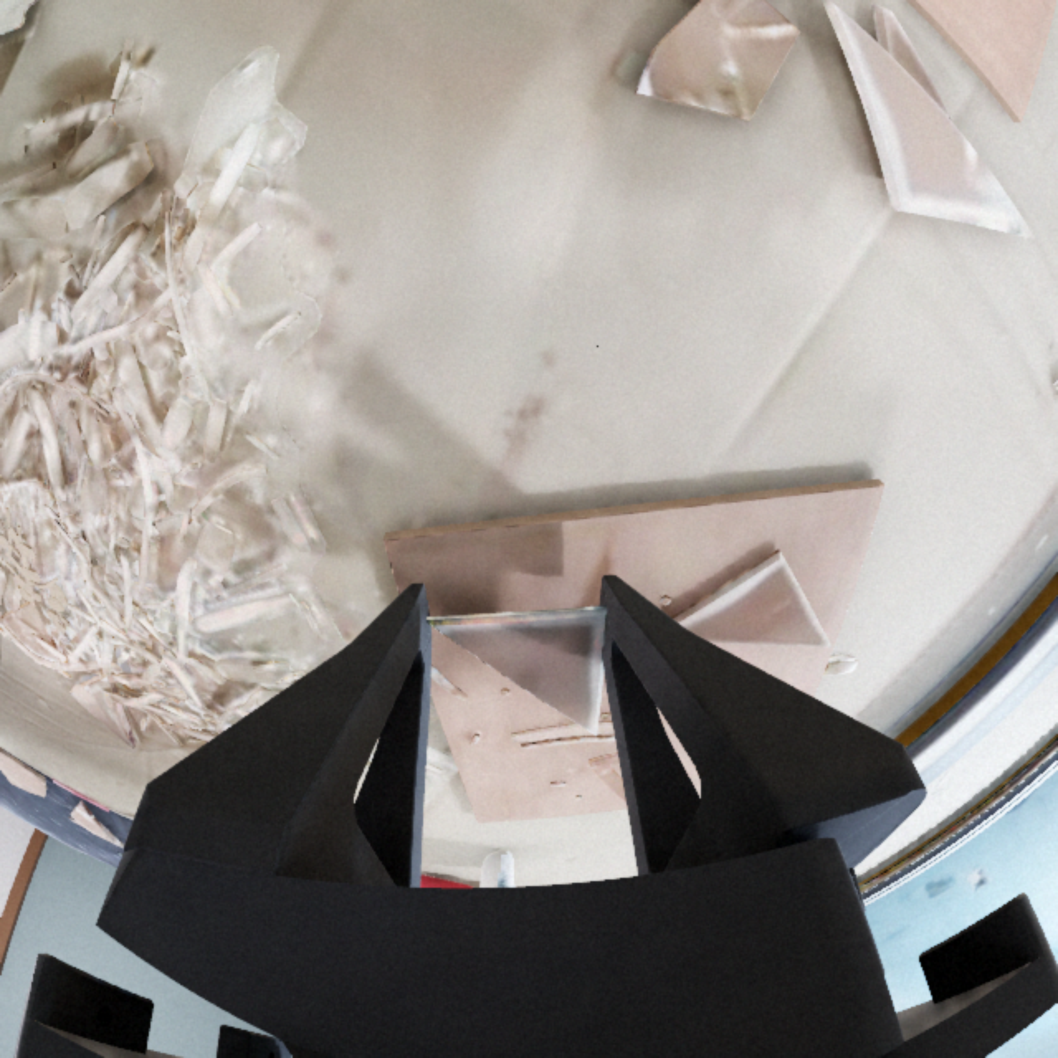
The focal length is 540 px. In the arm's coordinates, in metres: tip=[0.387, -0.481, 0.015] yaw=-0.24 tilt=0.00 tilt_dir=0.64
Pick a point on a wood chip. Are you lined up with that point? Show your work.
Wood chip: at (119, 726)
Going straight down, the gripper lands at: (513, 581)
Error right in the picture ≈ -0.152 m
Error up in the picture ≈ -0.068 m
Picture right, in the arm's axes = (cos(yaw), sin(yaw)) = (cos(-0.24), sin(-0.24)) = (0.971, -0.238)
Picture up, in the arm's axes = (-sin(yaw), cos(yaw)) = (0.238, 0.971)
Move = error right × picture right + error up × picture up = -0.152 × (0.971, -0.238) + (-0.068) × (0.238, 0.971) = (-0.164, -0.030) m
New position = tip + move = (0.387, -0.481) + (-0.164, -0.030) = (0.223, -0.511) m
Length of the move = √((-0.164)² + (-0.030)²) = 0.167 m
Lined up (within 0.02 m)? 0.167 ≥ 0.02, so no
